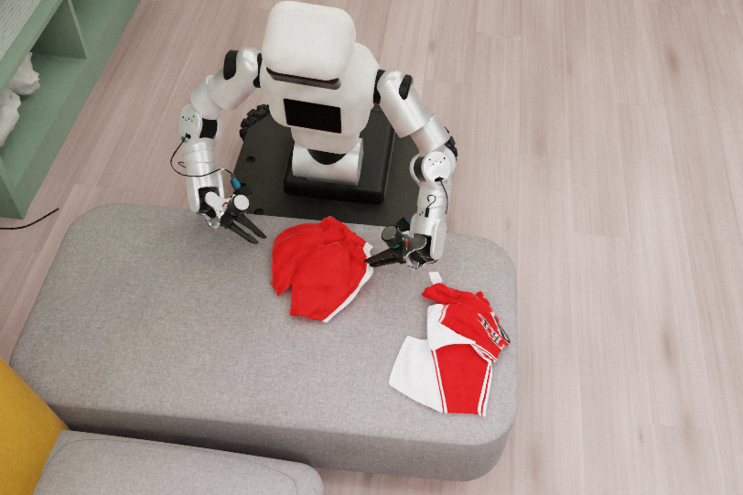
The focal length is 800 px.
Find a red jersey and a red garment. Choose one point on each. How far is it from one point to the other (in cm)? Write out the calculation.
Red jersey: at (453, 334), depth ≈ 178.6 cm
Red garment: at (325, 287), depth ≈ 184.6 cm
Difference across the image ≈ 30.8 cm
Depth difference = 184.6 − 178.6 = 6.0 cm
Distance = √(difference across the image² + depth difference²) = √(30.8² + 6.0²) = 31.4 cm
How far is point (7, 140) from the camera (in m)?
2.501
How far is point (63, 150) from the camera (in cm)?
264.2
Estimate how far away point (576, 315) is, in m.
2.314
